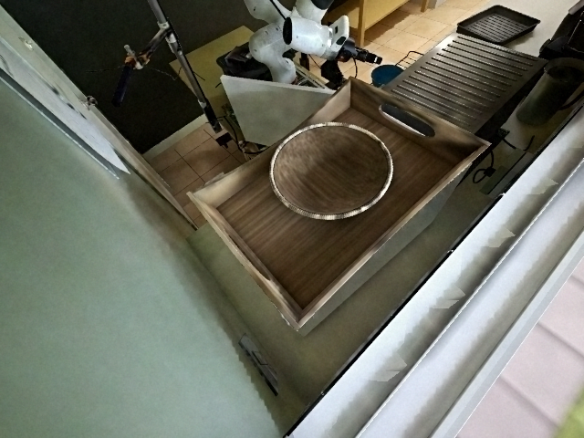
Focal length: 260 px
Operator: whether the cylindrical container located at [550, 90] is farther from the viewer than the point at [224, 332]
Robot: Yes.
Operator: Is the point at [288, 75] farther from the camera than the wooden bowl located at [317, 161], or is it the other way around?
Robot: Looks like the point at [288, 75].
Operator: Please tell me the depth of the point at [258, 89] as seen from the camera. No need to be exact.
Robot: Roughly 83cm from the viewpoint.
